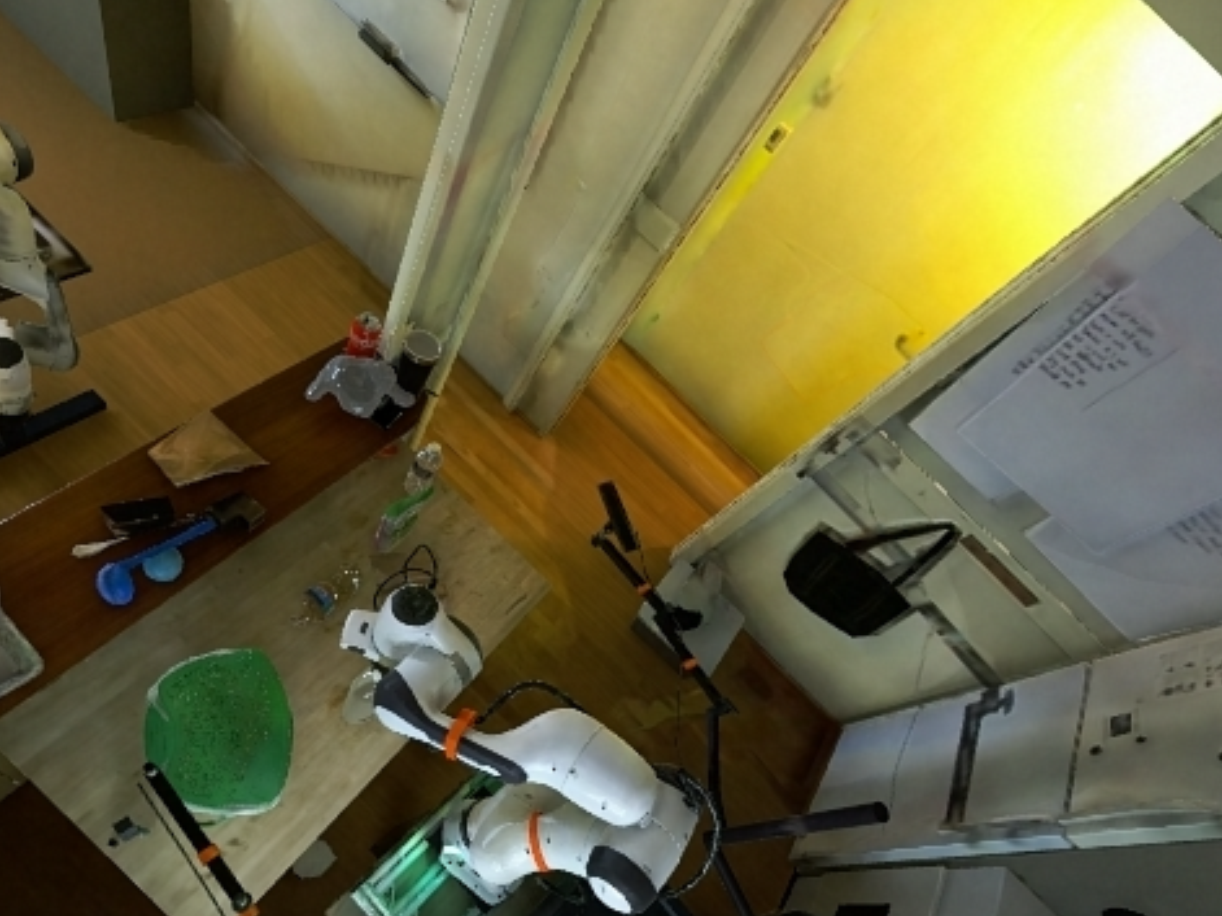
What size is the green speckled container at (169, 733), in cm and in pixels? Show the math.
True size ≈ 25.2 cm
Opposite edges: (210, 654), (225, 804)
Size in the image = √((225 - 210)² + (804 - 654)²) = 151 px
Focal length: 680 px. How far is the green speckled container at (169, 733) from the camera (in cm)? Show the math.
Depth = focal length × true size / size in the image = 680 × 25.2 / 151 = 113.5 cm
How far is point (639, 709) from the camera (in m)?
2.773
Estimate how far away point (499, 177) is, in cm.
139.4
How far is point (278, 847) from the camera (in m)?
1.288
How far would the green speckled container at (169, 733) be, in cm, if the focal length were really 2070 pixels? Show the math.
Depth = focal length × true size / size in the image = 2070 × 25.2 / 151 = 345.5 cm
